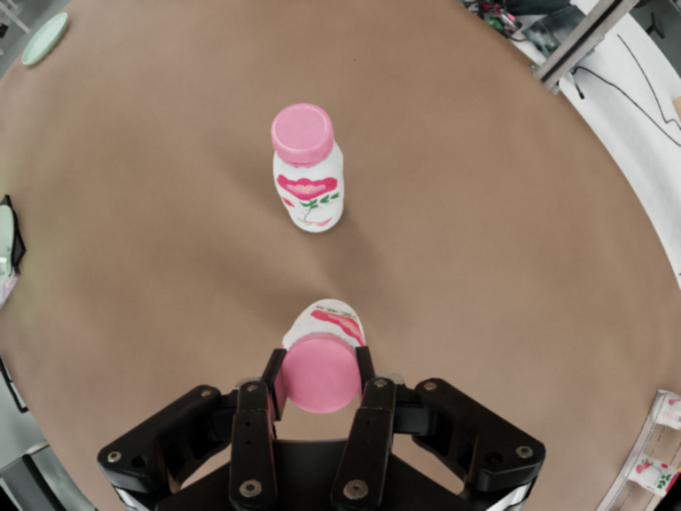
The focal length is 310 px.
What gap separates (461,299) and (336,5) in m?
0.531

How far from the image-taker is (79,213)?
37.0 centimetres

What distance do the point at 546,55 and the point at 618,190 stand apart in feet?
0.995

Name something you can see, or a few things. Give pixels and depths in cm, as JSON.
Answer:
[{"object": "bottle rack", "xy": [659, 394], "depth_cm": 35.4}, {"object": "white bottle", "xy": [309, 359], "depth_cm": 14.1}]

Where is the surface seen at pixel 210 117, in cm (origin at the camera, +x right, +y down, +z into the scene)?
(-19.0, -20.2, 39.1)

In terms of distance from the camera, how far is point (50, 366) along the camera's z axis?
13.40 inches

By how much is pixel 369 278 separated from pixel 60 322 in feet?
1.664

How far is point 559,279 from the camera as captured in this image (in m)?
0.382

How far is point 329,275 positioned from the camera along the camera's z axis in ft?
1.223

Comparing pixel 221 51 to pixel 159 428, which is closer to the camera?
pixel 159 428

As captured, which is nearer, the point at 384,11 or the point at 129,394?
the point at 129,394

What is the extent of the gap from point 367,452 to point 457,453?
0.040m

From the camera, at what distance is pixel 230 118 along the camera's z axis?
39.1 centimetres

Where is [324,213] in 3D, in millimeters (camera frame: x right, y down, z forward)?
(-16, -41, 298)

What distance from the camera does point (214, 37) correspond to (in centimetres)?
40.8

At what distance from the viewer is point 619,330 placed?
37.7 cm

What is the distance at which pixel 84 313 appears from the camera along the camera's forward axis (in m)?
0.354

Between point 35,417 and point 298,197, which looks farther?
point 35,417
